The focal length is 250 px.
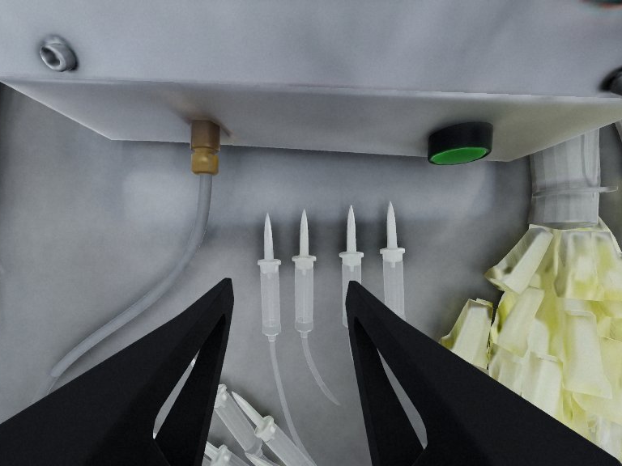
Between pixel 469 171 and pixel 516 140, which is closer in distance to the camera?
pixel 516 140

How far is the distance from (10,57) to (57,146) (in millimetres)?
102

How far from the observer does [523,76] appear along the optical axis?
101 millimetres

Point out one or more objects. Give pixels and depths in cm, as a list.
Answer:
- translucent hose [146, 299]: 13.4 cm

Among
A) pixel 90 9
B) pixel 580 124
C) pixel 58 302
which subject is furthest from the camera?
pixel 58 302

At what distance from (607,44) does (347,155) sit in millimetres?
106

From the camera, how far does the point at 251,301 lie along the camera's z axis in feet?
0.540

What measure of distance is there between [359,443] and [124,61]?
24.8 cm

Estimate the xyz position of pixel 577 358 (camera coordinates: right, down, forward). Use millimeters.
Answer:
(139, 67, 148)

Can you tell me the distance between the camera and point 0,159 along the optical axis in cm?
14.3

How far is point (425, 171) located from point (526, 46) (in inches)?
3.27

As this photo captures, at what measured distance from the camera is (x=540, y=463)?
3.8 cm

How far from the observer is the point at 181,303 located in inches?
6.28

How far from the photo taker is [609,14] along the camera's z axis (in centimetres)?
9.1

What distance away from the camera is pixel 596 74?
0.104 metres

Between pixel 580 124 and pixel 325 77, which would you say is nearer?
pixel 325 77

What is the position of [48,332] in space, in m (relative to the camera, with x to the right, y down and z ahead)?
(-0.181, 0.069, 0.150)

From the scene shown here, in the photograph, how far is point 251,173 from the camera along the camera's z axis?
16.1 centimetres
